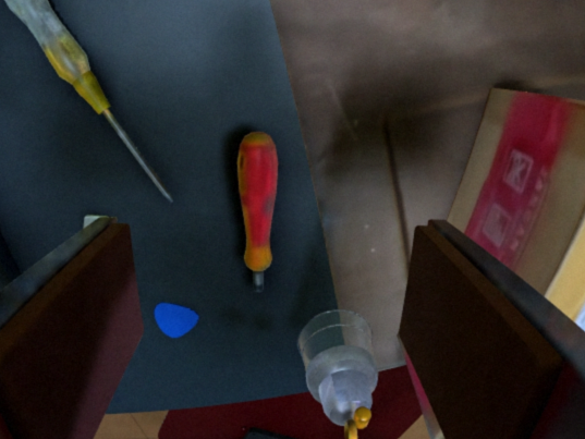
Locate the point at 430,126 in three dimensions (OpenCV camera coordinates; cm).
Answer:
(7.9, -5.3, 22.0)

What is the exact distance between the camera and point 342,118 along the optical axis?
0.710 ft

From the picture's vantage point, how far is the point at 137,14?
185mm

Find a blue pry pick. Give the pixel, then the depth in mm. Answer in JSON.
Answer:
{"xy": [180, 320], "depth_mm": 257}

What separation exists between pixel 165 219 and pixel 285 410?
713mm

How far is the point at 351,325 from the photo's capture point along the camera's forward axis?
248mm

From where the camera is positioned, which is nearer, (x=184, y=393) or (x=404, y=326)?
(x=404, y=326)

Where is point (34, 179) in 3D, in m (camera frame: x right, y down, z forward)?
(-0.159, -0.026, 0.216)

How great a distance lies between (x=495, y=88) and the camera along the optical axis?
0.20 meters

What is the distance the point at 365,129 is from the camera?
0.719 ft

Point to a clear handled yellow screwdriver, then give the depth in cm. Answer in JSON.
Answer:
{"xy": [35, 2], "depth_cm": 16.2}

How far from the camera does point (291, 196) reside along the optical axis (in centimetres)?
22.9

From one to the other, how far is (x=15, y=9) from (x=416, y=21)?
0.21 metres

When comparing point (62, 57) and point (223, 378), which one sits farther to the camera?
point (223, 378)

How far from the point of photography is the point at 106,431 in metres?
1.30

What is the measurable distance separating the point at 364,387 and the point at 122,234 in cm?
18.6

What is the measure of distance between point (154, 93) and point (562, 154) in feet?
0.65

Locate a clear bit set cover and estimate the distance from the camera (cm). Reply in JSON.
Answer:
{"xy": [345, 363], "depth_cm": 22.1}

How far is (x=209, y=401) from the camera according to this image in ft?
0.95

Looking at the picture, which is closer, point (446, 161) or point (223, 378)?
point (446, 161)
